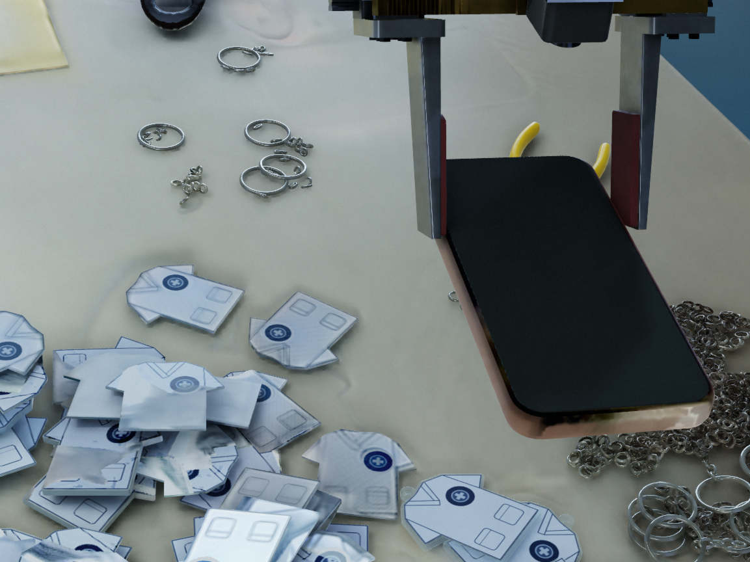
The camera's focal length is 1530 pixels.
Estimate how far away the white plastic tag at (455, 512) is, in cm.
64.0
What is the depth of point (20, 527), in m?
0.613
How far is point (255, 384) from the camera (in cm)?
68.2
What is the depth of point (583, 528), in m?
0.647
